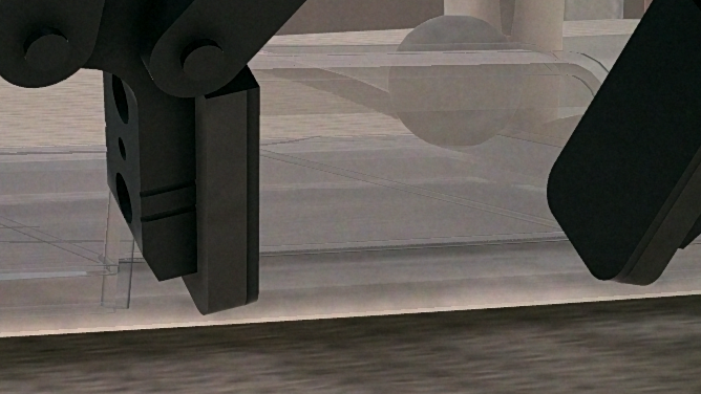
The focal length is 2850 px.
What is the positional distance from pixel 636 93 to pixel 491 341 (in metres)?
0.040

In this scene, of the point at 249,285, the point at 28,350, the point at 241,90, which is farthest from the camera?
the point at 28,350

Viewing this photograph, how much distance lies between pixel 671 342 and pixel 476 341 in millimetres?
26

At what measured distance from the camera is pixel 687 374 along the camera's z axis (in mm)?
363

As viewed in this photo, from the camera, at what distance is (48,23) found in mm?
310

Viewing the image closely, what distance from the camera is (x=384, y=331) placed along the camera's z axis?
0.395 meters

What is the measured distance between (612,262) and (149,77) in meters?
0.078

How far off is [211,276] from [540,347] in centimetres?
5.7

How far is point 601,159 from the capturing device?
0.380 m

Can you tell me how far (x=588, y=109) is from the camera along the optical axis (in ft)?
1.260

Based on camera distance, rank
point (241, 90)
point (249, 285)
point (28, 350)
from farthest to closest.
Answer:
point (28, 350) → point (249, 285) → point (241, 90)

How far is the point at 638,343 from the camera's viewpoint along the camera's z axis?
38.6 centimetres

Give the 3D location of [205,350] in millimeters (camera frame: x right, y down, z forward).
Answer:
(-19, 21, 380)

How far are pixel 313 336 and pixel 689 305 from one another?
60mm

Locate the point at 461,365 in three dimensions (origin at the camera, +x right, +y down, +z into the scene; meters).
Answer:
(0.014, 0.022, 0.370)

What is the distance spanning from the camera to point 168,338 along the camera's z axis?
38.9 cm

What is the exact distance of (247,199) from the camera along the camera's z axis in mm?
340

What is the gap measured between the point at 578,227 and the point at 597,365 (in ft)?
0.072

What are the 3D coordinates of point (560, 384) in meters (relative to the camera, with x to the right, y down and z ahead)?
(0.026, 0.023, 0.356)

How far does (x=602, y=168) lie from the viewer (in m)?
0.380

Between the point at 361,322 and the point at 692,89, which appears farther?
the point at 361,322

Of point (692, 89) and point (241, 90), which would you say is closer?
point (241, 90)

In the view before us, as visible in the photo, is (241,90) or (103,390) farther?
(103,390)
